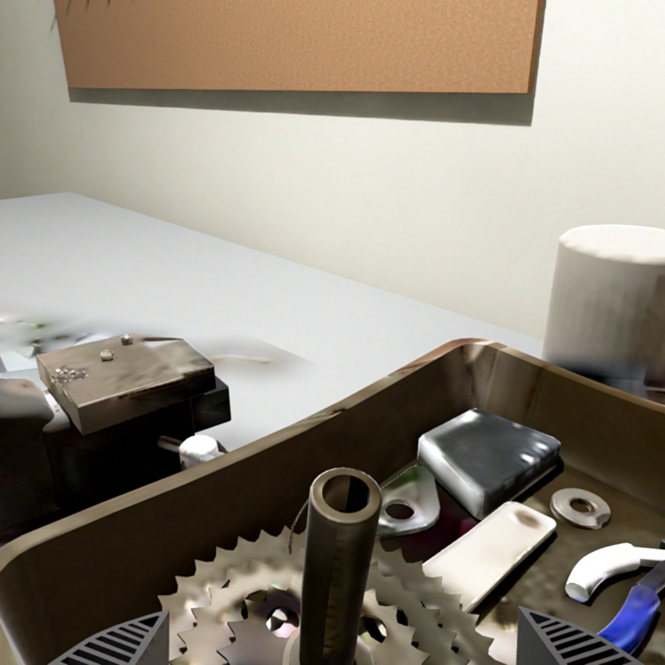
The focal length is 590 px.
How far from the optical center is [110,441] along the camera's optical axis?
1.311 feet

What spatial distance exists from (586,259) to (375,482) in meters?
0.31

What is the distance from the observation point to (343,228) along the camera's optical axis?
3.135 ft

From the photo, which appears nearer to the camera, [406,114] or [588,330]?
[588,330]

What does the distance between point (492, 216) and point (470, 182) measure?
0.05 m

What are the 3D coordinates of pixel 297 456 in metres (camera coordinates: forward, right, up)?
(0.359, -0.022, -0.076)

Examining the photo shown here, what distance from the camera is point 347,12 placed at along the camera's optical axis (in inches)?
31.94

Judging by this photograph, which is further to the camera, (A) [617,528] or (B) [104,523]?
(A) [617,528]

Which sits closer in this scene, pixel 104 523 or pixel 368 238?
pixel 104 523

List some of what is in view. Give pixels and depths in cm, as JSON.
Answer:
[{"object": "large metal washer", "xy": [599, 517], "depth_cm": 38.4}, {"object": "dark grey metal block", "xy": [500, 471], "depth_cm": 39.6}, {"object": "metal hanger plate", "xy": [423, 497], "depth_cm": 40.1}]

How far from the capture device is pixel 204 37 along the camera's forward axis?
3.482 feet

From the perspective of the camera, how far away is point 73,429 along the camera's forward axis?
1.252ft

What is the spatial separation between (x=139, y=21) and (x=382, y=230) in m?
0.74

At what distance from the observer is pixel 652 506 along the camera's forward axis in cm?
39.5

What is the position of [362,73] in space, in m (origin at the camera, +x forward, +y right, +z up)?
(0.823, 0.041, 0.361)

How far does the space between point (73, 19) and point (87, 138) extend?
0.925ft

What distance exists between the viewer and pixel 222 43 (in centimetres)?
102.8

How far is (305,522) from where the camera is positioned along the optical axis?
0.37 metres
